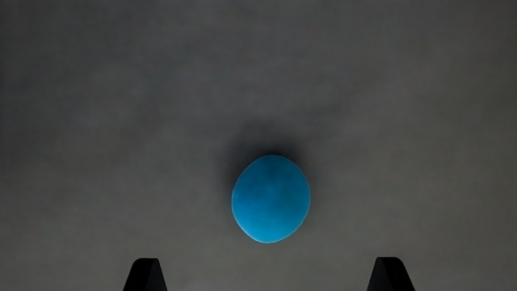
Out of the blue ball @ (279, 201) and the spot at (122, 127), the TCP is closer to the blue ball @ (279, 201).
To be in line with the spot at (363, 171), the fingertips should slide 2 inches to the right.
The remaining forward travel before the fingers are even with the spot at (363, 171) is 2 inches.
